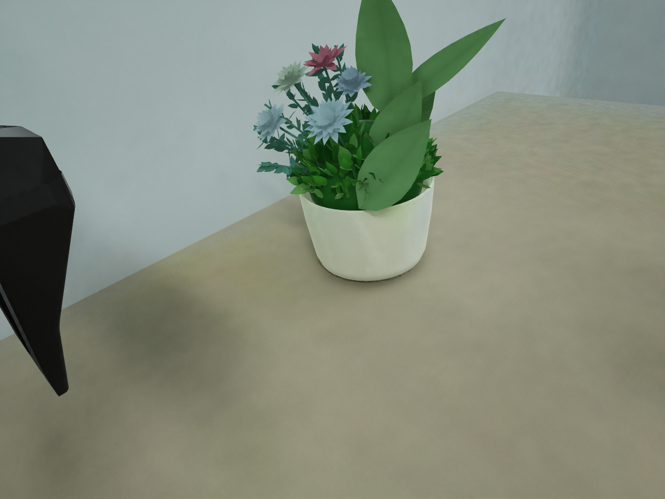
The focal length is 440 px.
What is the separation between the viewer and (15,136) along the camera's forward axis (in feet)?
0.299

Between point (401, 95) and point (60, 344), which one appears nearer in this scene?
point (60, 344)

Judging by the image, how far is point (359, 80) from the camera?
0.330 m

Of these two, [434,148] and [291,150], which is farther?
[291,150]

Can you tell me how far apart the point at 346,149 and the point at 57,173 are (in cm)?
25.8

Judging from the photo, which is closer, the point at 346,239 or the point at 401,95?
the point at 401,95

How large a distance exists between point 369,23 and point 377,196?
12.3 cm

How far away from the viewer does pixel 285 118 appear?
38.8 cm

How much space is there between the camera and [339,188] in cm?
35.1

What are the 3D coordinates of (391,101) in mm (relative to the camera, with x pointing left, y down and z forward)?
(-43, -108, 324)

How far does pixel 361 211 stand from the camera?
1.147ft

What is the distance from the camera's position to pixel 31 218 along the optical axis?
0.096 m

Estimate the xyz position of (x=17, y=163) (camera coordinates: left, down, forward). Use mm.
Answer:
(65, -18, 92)

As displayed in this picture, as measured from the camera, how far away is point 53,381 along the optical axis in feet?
0.440

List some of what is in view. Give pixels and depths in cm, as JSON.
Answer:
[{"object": "potted plant", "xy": [349, 181], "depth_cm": 34.4}]

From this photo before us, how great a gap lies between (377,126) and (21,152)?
0.276 m

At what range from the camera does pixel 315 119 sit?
318 mm

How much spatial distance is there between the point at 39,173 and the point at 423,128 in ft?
0.819
